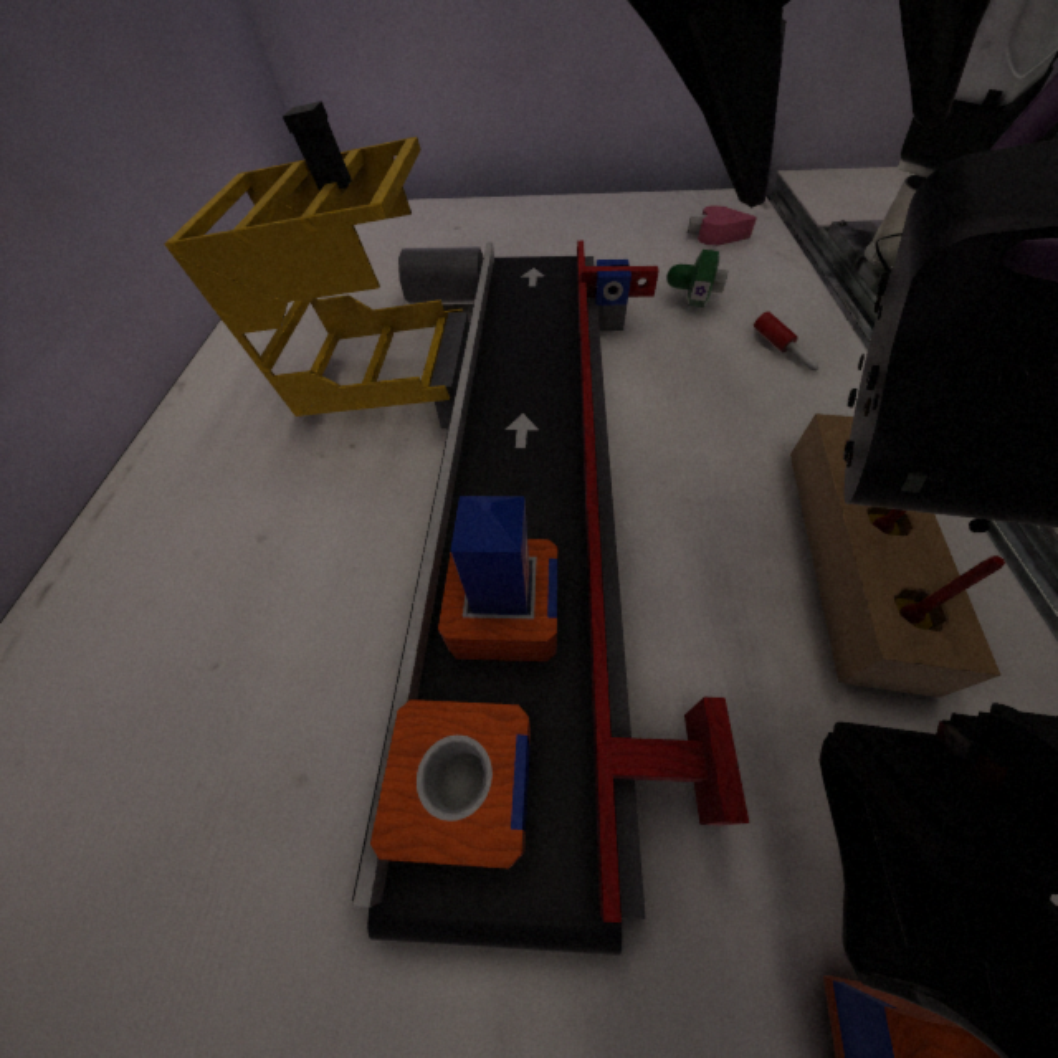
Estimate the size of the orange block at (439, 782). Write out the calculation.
Real size ≈ 6.2 cm
Opposite edges: (383, 780), (527, 787)
Size in the image = sqrt((527 - 383)^2 + (787 - 780)^2) = 144 px
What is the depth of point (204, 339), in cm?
50.4
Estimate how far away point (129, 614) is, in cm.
31.7
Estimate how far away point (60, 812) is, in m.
0.250
